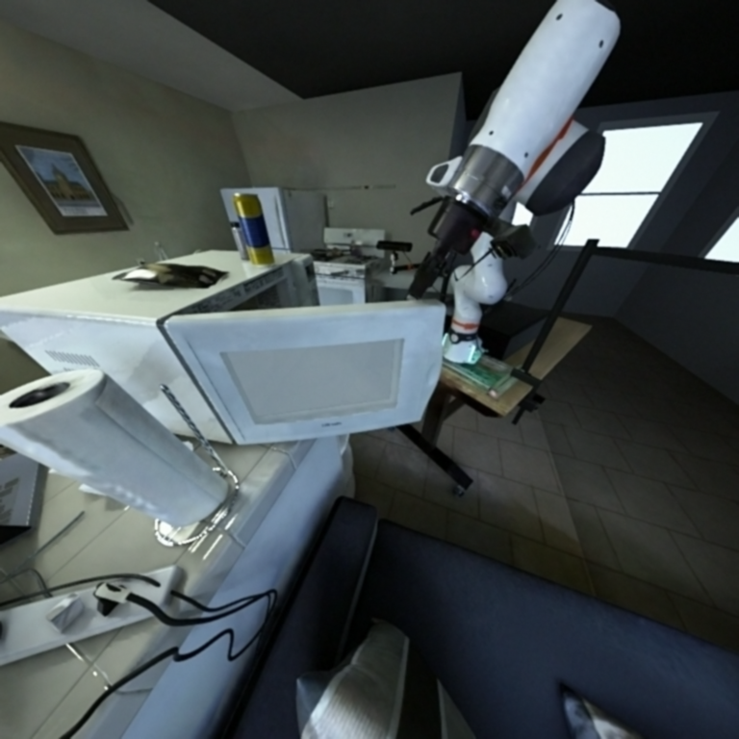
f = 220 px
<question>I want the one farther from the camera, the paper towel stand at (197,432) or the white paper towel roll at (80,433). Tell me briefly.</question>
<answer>The paper towel stand is farther.</answer>
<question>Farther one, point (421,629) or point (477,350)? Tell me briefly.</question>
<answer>Point (477,350) is deeper.</answer>
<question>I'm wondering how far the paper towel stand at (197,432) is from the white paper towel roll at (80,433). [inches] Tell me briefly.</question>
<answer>approx 6 inches</answer>
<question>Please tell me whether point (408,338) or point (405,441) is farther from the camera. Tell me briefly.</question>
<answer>My answer is point (405,441).</answer>
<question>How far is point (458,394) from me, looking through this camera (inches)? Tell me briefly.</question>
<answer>39 inches or so.</answer>
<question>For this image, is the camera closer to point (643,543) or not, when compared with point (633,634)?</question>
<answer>no</answer>
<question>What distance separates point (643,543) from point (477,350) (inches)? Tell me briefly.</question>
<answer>Close to 50 inches.</answer>
